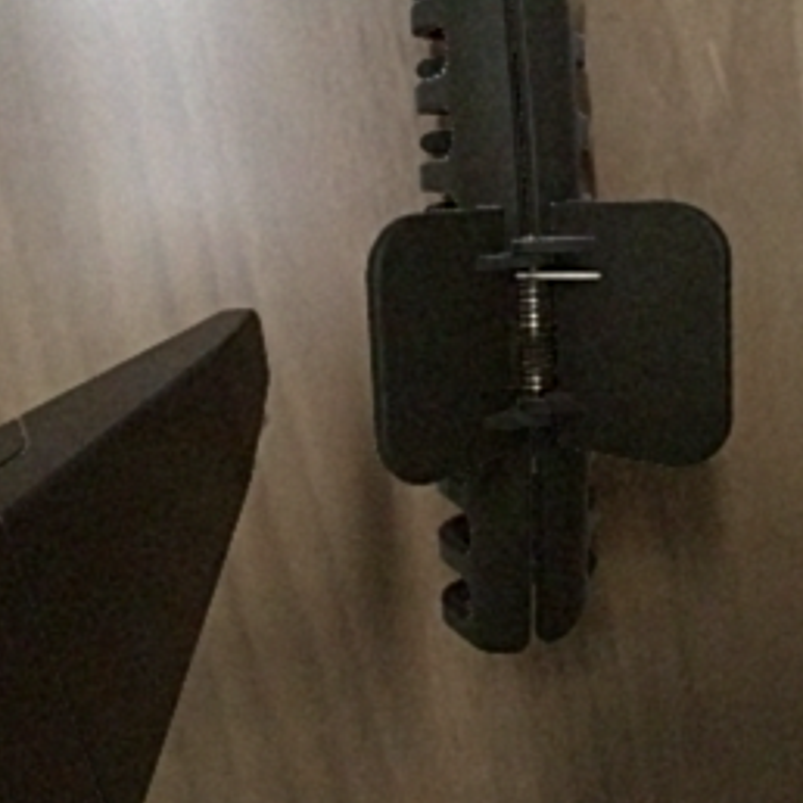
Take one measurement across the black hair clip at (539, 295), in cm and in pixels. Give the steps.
Actual size ≈ 4.3 cm
Opposite edges: (367, 303), (730, 288)
Size in the image = sqrt((730 - 367)^2 + (303 - 288)^2) = 363 px
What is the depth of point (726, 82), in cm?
16.2
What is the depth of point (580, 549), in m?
0.14
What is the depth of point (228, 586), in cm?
16.7
